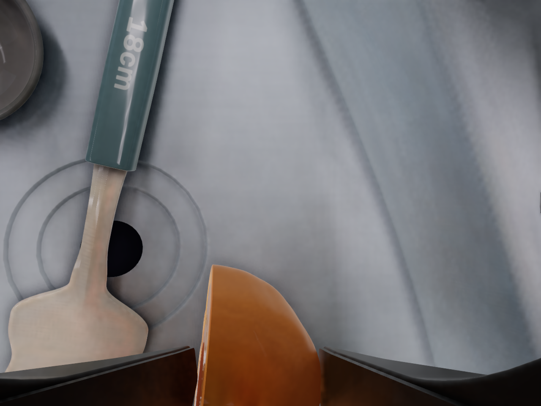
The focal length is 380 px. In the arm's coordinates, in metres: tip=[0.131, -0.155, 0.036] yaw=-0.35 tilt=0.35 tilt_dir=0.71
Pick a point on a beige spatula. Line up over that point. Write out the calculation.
Beige spatula: at (57, 319)
Spot straight below the gripper: (246, 327)
Offset right in the image ≈ -0.057 m
Offset up in the image ≈ 0.005 m
Image right, in the arm's axes = (cos(yaw), sin(yaw)) = (cos(-0.35), sin(-0.35)) = (0.939, -0.343)
Image up, in the arm's axes = (-sin(yaw), cos(yaw)) = (0.343, 0.939)
Move = offset right * image right + offset up * image up = -0.057 * (0.939, -0.343) + 0.005 * (0.343, 0.939) = (-0.052, 0.024) m
New position = tip + move = (0.131, -0.155) + (-0.052, 0.024) = (0.079, -0.131) m
Length of the move = sqrt((-0.052)^2 + 0.024^2) = 0.057 m
Lined up already (within 0.02 m)? 0.057 >= 0.02, so no
